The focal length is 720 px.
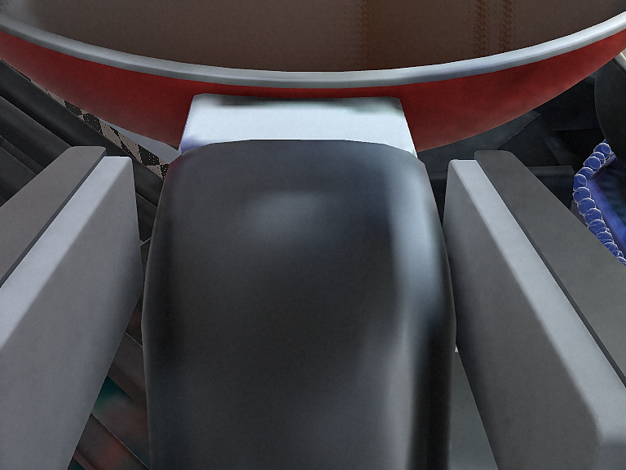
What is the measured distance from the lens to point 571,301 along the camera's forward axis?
0.054 m

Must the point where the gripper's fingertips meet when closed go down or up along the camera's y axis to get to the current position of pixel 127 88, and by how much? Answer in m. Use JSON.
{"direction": "up", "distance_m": 0.022}

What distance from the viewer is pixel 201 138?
9.9 centimetres

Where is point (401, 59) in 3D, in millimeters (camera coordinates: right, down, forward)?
(18, -36, 149)

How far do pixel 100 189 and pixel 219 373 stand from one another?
25 millimetres

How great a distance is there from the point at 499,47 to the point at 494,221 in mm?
94

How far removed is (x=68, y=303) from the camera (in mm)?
62

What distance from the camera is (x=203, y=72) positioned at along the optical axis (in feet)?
0.356

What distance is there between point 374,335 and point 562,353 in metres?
0.019

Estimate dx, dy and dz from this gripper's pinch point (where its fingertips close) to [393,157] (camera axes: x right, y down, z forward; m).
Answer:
(0.013, -0.008, 0.004)

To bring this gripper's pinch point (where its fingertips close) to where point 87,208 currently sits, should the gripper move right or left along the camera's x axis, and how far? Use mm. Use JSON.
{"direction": "left", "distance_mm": 19}

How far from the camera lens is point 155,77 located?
0.363 feet

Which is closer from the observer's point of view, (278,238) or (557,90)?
(278,238)

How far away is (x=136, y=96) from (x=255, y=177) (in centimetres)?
4.2

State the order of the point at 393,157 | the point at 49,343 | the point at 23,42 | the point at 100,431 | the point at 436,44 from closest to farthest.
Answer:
the point at 49,343
the point at 393,157
the point at 23,42
the point at 436,44
the point at 100,431

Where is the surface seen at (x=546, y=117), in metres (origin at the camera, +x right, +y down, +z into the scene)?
(0.127, -0.064, 0.393)

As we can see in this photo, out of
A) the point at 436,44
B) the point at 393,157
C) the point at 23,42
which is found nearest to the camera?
the point at 393,157

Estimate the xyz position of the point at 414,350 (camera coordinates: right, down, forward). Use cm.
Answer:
(0.9, 1.0, 6.3)

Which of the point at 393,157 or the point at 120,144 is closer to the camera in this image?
the point at 393,157

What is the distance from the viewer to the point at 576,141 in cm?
40.0

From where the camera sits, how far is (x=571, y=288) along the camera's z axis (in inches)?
2.16

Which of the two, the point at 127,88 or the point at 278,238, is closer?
the point at 278,238

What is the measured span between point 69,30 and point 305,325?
118mm

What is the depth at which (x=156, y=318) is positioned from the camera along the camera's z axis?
2.67 inches

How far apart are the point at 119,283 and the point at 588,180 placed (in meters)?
0.332

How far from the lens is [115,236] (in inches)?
3.02

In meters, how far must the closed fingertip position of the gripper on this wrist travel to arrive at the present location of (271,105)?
0.027
